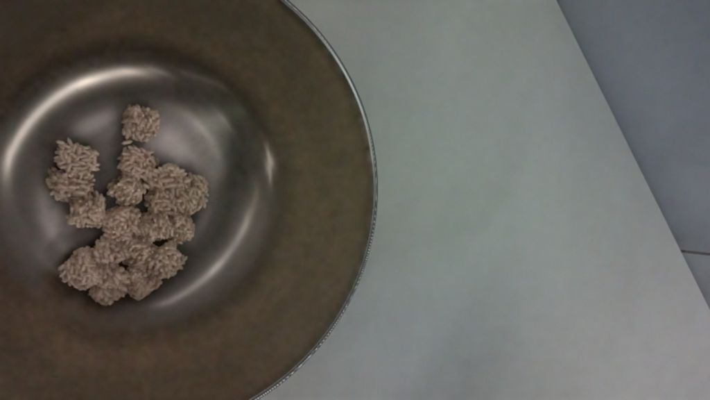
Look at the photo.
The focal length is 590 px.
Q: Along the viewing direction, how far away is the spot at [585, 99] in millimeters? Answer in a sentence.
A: The camera is separated from the spot at [585, 99] by 555 millimetres.
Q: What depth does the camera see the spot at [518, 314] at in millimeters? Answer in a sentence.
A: The depth of the spot at [518, 314] is 519 millimetres.
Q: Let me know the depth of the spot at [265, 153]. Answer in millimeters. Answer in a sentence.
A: Seen from the camera, the spot at [265, 153] lies at a depth of 367 millimetres.
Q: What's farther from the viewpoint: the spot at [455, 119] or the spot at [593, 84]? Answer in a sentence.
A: Of the spot at [455, 119] and the spot at [593, 84], the one sitting further away is the spot at [593, 84].
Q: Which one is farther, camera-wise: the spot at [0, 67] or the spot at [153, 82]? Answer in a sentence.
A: Out of the spot at [0, 67] and the spot at [153, 82], the one further from the camera is the spot at [153, 82].
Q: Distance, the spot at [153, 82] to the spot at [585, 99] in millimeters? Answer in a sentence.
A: A string stretched from the spot at [153, 82] to the spot at [585, 99] would measure 400 millimetres.
